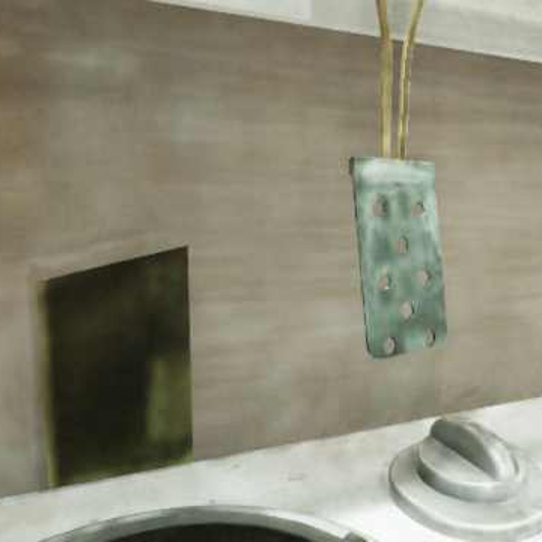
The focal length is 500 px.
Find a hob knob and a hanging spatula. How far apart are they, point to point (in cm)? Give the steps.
Hob knob: at (491, 476), depth ~ 14.5 cm
Hanging spatula: at (401, 193), depth ~ 12.7 cm
Gap in the image plane ~ 8.5 cm
Depth gap = 14.5 - 12.7 = 1.8 cm
Straight-line distance = sqrt(gap in the image plane**2 + depth gap**2) = sqrt(8.5**2 + 1.8**2) = 8.7 cm
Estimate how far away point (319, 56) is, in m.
0.176
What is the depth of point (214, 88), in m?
0.163
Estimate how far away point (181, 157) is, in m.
0.162
